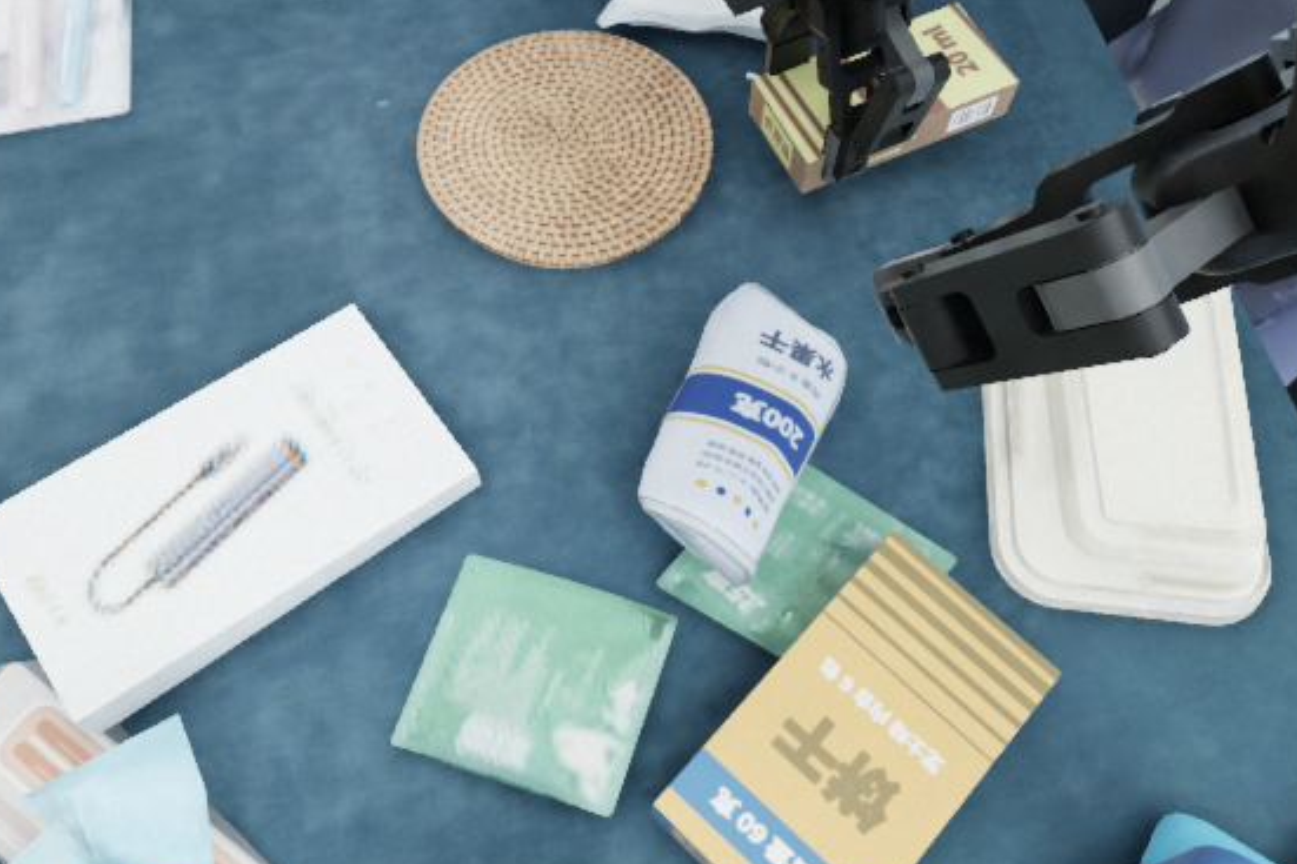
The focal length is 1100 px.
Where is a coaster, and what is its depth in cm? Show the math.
Position in the image: (561, 130)
Endpoints: (416, 149), (712, 149)
Size in pixels = 712 − 416 = 296 px
Physical size ≈ 15.7 cm
Depth = focal length × physical size / size in pixels = 1100 × 15.7 / 296 = 58.3 cm
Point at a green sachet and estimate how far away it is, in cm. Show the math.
Position in the image: (537, 660)
Endpoints: (430, 645), (644, 717)
Size in pixels = √((644 − 430)² + (717 − 645)²) = 226 px
Physical size ≈ 9.7 cm
Depth = focal length × physical size / size in pixels = 1100 × 9.7 / 226 = 47.2 cm
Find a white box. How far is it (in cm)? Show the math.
Position in the image: (111, 533)
Endpoints: (23, 633), (427, 402)
Size in pixels = √((427 − 23)² + (633 − 402)²) = 465 px
Physical size ≈ 19.2 cm
Depth = focal length × physical size / size in pixels = 1100 × 19.2 / 465 = 45.4 cm
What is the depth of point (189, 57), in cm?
61.8
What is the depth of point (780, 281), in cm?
55.6
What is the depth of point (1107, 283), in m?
0.177
